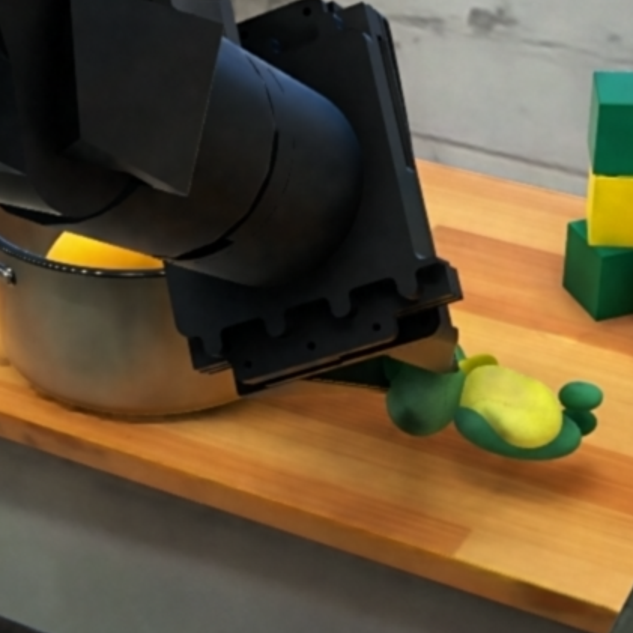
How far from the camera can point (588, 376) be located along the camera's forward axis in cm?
58.3

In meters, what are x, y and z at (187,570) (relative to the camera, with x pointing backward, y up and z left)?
(-0.581, -0.093, 0.047)

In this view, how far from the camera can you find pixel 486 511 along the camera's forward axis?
0.517 m

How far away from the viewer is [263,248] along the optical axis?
407 millimetres

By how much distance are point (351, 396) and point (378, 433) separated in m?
0.025

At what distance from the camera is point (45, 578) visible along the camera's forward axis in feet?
2.061

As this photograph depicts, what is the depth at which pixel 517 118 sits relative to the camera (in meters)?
0.701

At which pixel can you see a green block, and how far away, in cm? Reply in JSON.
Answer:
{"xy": [626, 136], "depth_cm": 58.0}

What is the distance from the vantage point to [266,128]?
38.1 centimetres

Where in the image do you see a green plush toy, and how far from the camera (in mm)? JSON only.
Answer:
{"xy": [530, 420], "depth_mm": 494}

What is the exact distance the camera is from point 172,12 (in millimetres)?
308

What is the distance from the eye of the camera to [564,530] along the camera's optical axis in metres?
0.508

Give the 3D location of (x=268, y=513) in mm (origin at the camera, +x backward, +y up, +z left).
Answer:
(-528, -66, 16)
